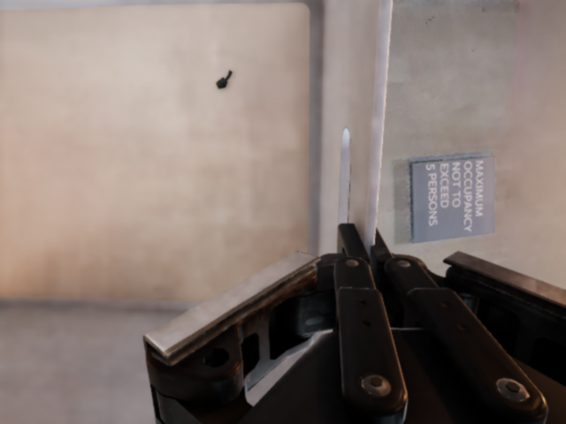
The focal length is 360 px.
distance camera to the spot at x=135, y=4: 256 millimetres
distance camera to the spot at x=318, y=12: 248 millimetres
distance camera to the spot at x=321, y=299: 116 millimetres
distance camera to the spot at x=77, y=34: 265 millimetres
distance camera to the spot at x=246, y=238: 313 millimetres
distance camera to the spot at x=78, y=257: 331 millimetres
